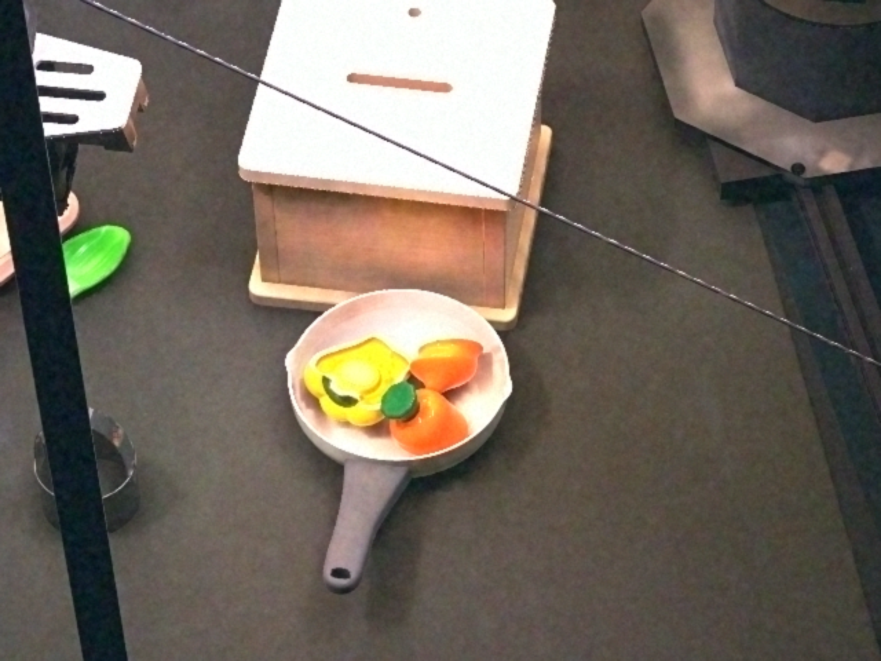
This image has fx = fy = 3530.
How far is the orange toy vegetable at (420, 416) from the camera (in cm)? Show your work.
Actual size ≈ 3.4 cm
Opposite edges: (391, 431), (449, 402)
Size in the image = sqrt((449 - 391)^2 + (431 - 402)^2) = 65 px
Distance = focal length * actual size / size in the image = 3530 * 3.4 / 65 = 184.6 cm
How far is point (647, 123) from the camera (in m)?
2.027
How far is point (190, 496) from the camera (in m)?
1.865
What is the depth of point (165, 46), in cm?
207.5
